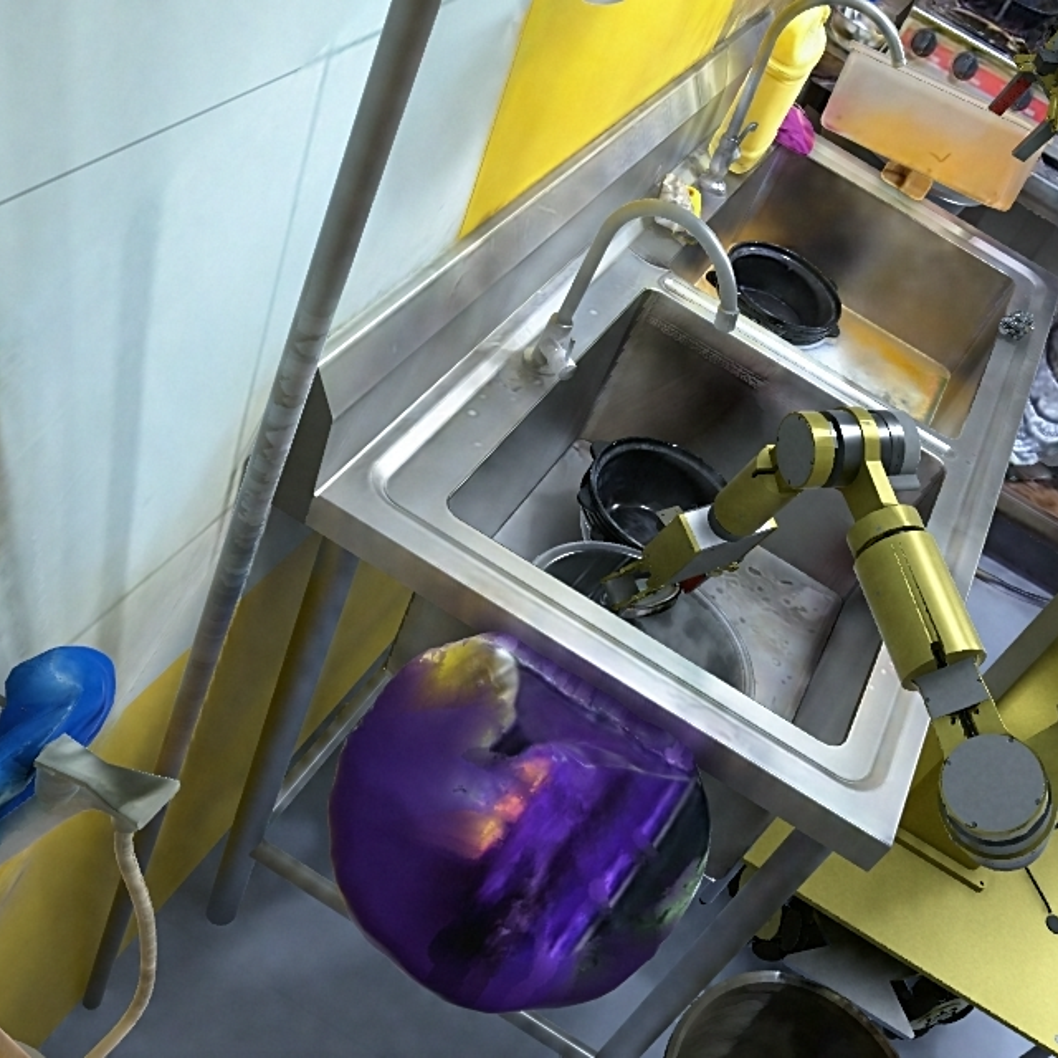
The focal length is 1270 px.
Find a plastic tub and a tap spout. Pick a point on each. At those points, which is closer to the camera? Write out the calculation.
Plastic tub: at (867, 96), depth ≈ 183.0 cm
Tap spout: at (710, 242), depth ≈ 112.3 cm
Comparison: 112.3 < 183.0
Answer: tap spout
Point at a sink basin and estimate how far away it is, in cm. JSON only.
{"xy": [795, 195], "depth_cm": 195.5}
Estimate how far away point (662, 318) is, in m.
1.514
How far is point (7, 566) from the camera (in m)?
0.742
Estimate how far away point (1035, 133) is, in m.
1.612
